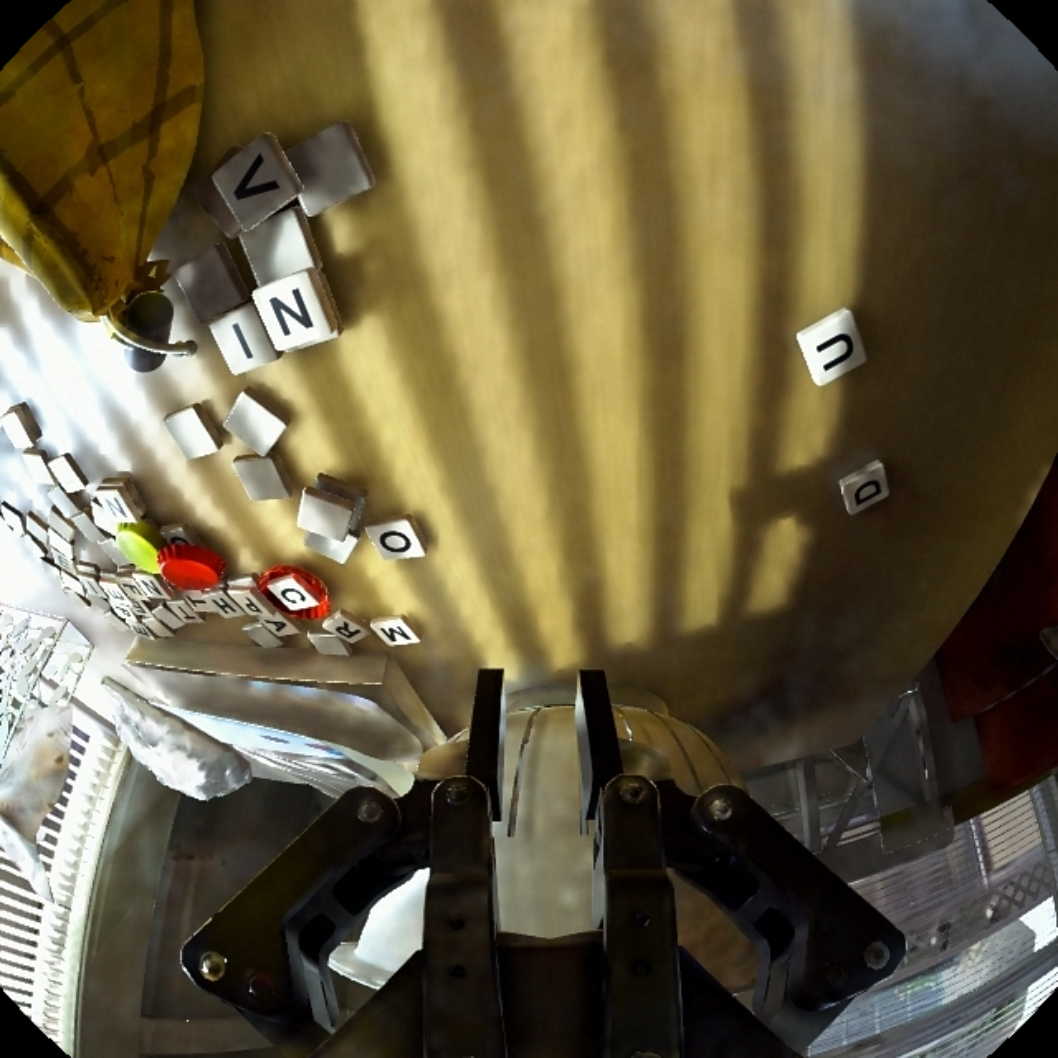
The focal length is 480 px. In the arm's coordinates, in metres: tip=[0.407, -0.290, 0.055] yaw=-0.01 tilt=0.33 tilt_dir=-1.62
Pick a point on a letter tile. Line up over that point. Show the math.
Letter tile: at (245, 192)
Spot straight below the gripper: (541, 546)
Error right in the image ≈ -0.071 m
Error up in the image ≈ 0.127 m
Image right, in the arm's axes = (cos(yaw), sin(yaw)) = (cos(-0.01), sin(-0.01)) = (1.000, -0.010)
Image up, in the arm's axes = (-sin(yaw), cos(yaw)) = (0.010, 1.000)
Move = error right · image right + error up · image up = -0.071 · (1.000, -0.010) + 0.127 · (0.010, 1.000) = (-0.070, 0.128) m
New position = tip + move = (0.407, -0.290) + (-0.070, 0.128) = (0.337, -0.162) m
Length of the move = √((-0.070)² + 0.128²) = 0.146 m
Lined up before moving (within 0.02 m)? 0.146 ≥ 0.02, so no
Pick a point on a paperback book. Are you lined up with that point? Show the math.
Paperback book: at (347, 690)
Spot straight below the gripper: (541, 546)
Error right in the image ≈ -0.096 m
Error up in the image ≈ -0.090 m
Image right, in the arm's axes = (cos(yaw), sin(yaw)) = (cos(-0.01), sin(-0.01)) = (1.000, -0.010)
Image up, in the arm's axes = (-sin(yaw), cos(yaw)) = (0.010, 1.000)
Move = error right · image right + error up · image up = -0.096 · (1.000, -0.010) + (-0.090) · (0.010, 1.000) = (-0.097, -0.089) m
New position = tip + move = (0.407, -0.290) + (-0.097, -0.089) = (0.310, -0.379) m
Length of the move = √((-0.097)² + (-0.089)²) = 0.132 m
Lined up (within 0.02 m)? 0.132 ≥ 0.02, so no
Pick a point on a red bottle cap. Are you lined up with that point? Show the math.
Red bottle cap: at (309, 576)
Spot straight below the gripper: (541, 546)
Error right in the image ≈ -0.095 m
Error up in the image ≈ -0.016 m
Image right, in the arm's axes = (cos(yaw), sin(yaw)) = (cos(-0.01), sin(-0.01)) = (1.000, -0.010)
Image up, in the arm's axes = (-sin(yaw), cos(yaw)) = (0.010, 1.000)
Move = error right · image right + error up · image up = -0.095 · (1.000, -0.010) + (-0.016) · (0.010, 1.000) = (-0.095, -0.015) m
New position = tip + move = (0.407, -0.290) + (-0.095, -0.015) = (0.312, -0.305) m
Length of the move = √((-0.095)² + (-0.015)²) = 0.096 m
Lined up (within 0.02 m)? 0.096 ≥ 0.02, so no
